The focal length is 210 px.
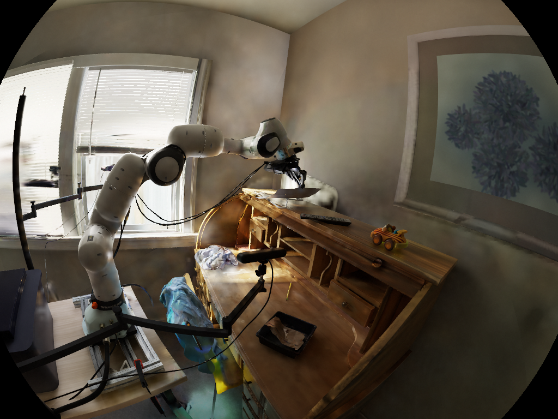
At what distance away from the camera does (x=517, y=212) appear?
331 mm

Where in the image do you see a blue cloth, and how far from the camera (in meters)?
(193, 312), 0.723 meters

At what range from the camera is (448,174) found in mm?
545

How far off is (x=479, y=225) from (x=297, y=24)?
170.4cm

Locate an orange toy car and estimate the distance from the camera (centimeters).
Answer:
[387, 232], 55.7 centimeters

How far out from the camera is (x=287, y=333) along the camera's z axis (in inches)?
27.28

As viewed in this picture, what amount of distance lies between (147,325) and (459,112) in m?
1.137

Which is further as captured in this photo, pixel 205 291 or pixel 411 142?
pixel 205 291

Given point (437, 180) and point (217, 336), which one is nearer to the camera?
point (217, 336)

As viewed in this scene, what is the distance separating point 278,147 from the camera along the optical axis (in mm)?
792

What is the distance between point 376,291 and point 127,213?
85.8 cm

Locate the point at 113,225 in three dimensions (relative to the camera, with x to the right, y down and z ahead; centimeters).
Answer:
(-51.9, 5.0, 51.7)

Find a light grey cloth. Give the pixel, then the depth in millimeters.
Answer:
[205,261], 1079 millimeters

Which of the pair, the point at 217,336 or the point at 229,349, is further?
the point at 229,349

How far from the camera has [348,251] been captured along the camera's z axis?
0.639 m

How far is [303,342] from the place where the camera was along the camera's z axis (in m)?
0.655

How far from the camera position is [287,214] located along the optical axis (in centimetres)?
95.3

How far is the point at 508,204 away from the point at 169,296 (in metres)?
1.326

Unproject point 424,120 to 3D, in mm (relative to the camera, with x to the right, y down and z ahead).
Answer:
(536, -329, 599)

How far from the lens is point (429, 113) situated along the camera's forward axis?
1.891 ft

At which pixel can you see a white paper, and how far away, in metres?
(304, 192), 1.040 metres
